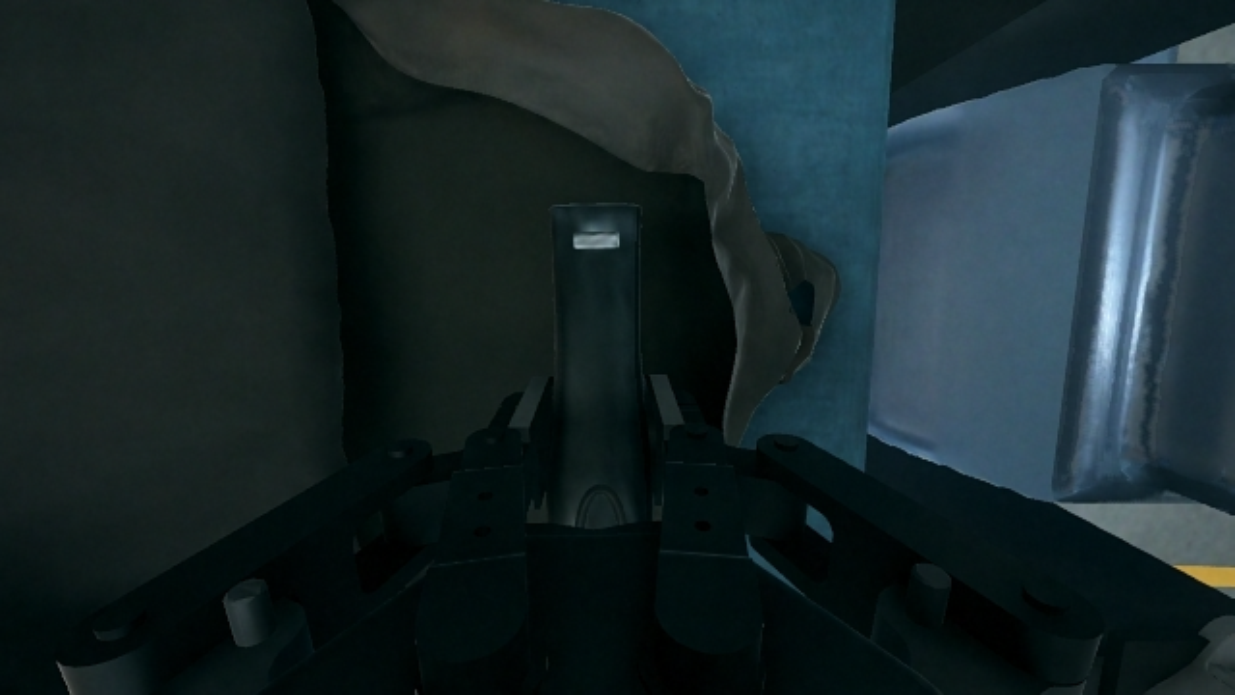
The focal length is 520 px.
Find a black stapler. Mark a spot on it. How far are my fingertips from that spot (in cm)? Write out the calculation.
Where the fingertips would meet: pixel (599, 414), depth ~ 15.4 cm
Black stapler: pixel (587, 263), depth ~ 13.6 cm
Ahead = object depth - fingertip depth = 13.6 - 15.4 = -1.8 cm
Right of the fingertips ~ -0.2 cm
Down from the fingertips ~ -4.2 cm
Distance = sqrt(ahead**2 + right**2 + down**2) = sqrt((-1.8)**2 + (-0.2)**2 + (-4.2)**2) = 4.6 cm
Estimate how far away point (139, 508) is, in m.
0.142
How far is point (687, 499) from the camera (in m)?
0.083
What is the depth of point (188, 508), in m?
0.150
